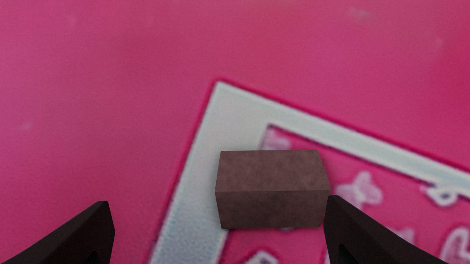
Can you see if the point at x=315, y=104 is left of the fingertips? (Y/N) N.
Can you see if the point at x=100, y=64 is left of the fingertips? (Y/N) Y.
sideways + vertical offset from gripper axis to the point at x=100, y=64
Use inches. 2.1 in left / 1.0 in up.
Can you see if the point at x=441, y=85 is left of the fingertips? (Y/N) N.
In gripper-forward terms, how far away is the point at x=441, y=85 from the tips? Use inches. Around 2.5 in.
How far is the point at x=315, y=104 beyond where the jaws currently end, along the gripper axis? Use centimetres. Around 6.0 cm.
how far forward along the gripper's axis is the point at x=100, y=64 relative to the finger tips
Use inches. Around 2.9 in.
